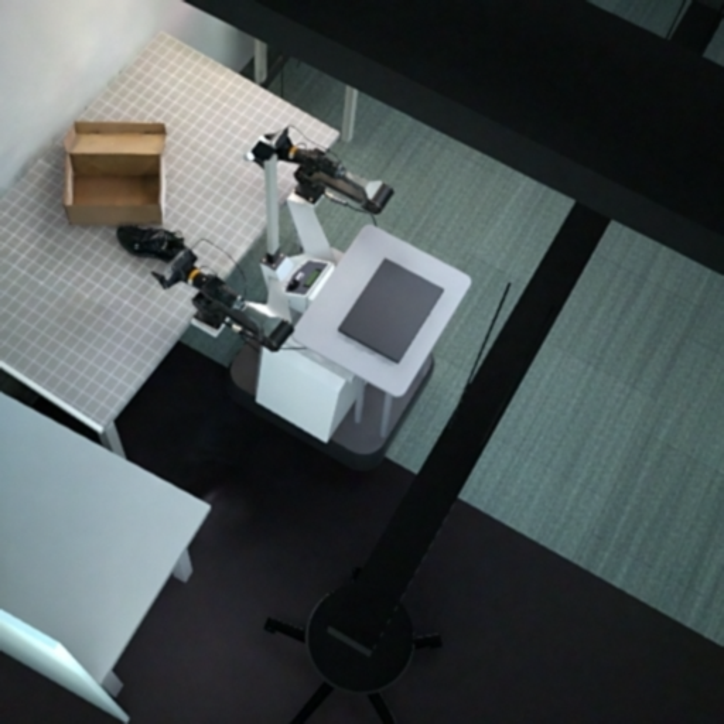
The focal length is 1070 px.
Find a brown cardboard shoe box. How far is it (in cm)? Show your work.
Position in the image: (135, 174)
Edge pixels: (65, 173), (166, 173)
Apparent size = 166 - 65 = 101 px
True size: about 33.6 cm
Depth = focal length * true size / apparent size = 1070 * 33.6 / 101 = 356.0 cm
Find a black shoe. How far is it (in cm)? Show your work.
Position in the image: (160, 238)
Edge pixels: (150, 258), (154, 227)
Apparent size = sqrt((154 - 150)^2 + (258 - 227)^2) = 31 px
True size: about 10.6 cm
Depth = focal length * true size / apparent size = 1070 * 10.6 / 31 = 365.9 cm
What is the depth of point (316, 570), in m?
3.96
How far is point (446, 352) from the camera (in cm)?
438.9
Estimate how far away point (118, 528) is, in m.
3.21
